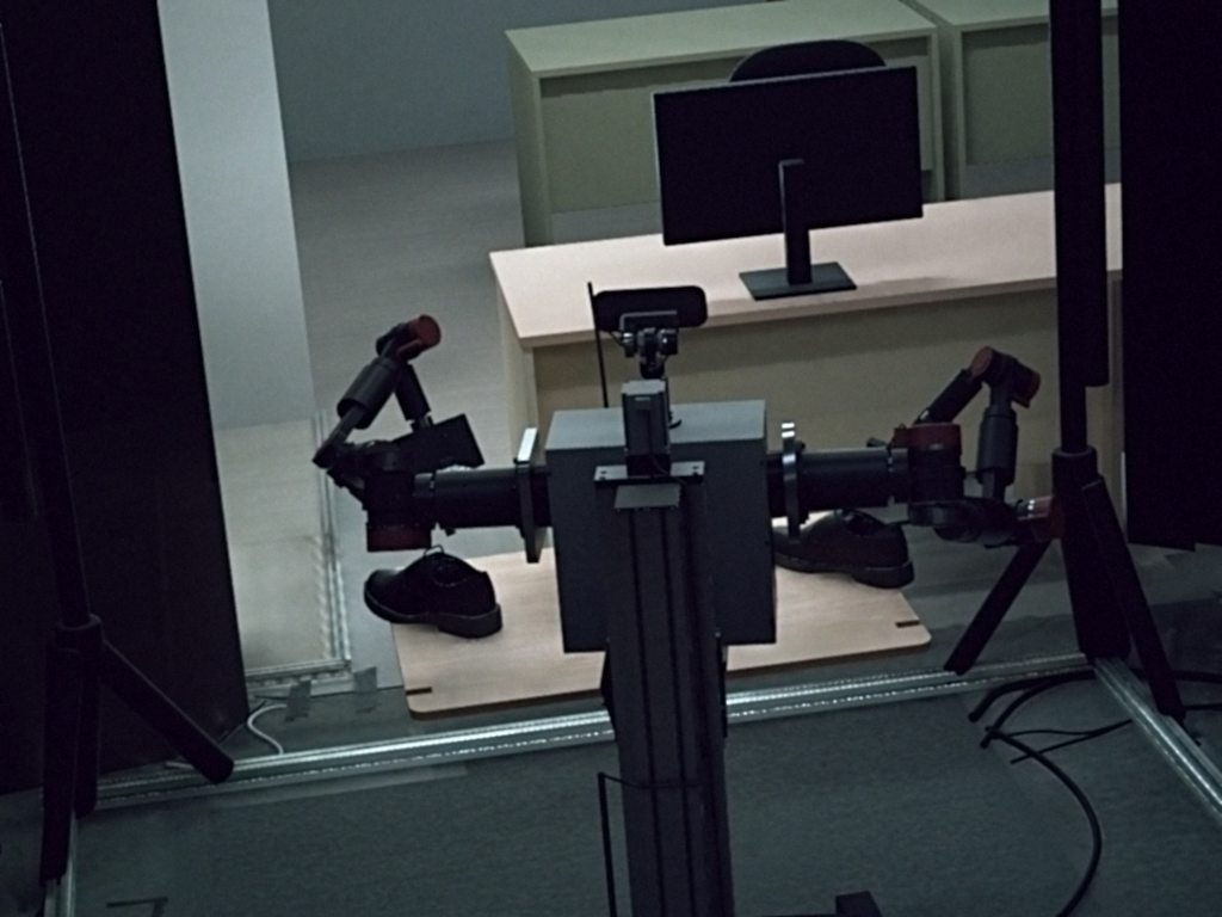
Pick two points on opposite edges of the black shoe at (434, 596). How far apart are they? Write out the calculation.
True size ≈ 11.6 cm
Edge pixels: (429, 624), (444, 552)
Size in the image = √((444 − 429)² + (624 − 552)²) = 74 px
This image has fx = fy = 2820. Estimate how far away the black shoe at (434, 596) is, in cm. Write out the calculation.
Depth = focal length × true size / size in the image = 2820 × 11.6 / 74 = 442.1 cm
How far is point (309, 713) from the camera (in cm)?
594.3
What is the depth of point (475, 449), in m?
4.432
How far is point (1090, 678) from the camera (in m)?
5.784
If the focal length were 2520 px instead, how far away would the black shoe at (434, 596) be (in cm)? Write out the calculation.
Depth = focal length × true size / size in the image = 2520 × 11.6 / 74 = 395.0 cm
